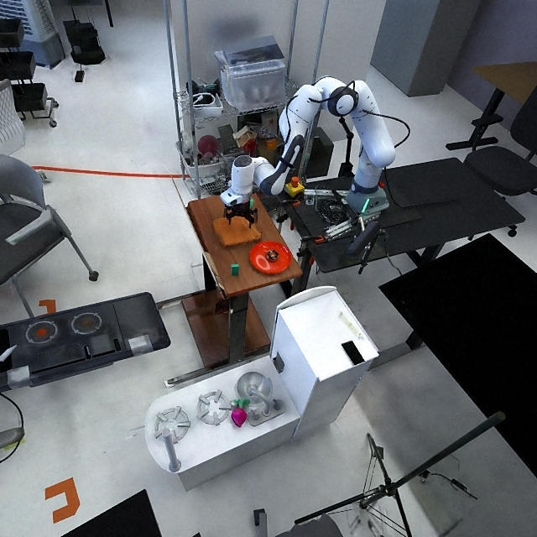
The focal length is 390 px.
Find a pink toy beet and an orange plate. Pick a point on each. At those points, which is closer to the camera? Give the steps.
Pink toy beet: pixel (238, 419), depth: about 149.4 cm
Orange plate: pixel (286, 256), depth: about 171.5 cm
Depths: 149.4 < 171.5
Closer: pink toy beet
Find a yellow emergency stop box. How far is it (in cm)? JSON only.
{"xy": [292, 188], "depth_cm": 195.9}
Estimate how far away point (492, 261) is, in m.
1.840
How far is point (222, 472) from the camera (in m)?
1.717
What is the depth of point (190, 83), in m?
2.267
